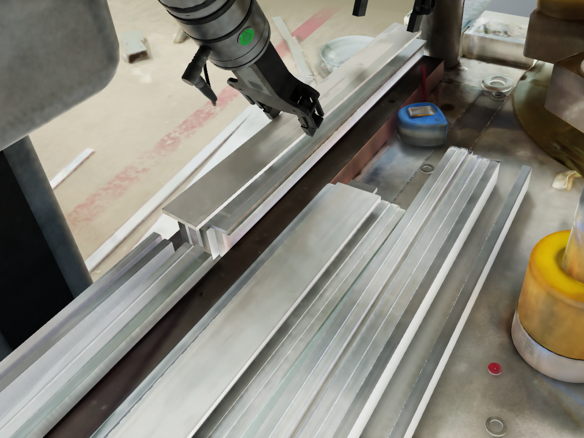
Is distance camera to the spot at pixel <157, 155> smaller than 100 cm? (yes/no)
No
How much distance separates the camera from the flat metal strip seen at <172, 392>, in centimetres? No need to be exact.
43 cm
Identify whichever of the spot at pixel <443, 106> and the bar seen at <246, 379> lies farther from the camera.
The spot at pixel <443, 106>
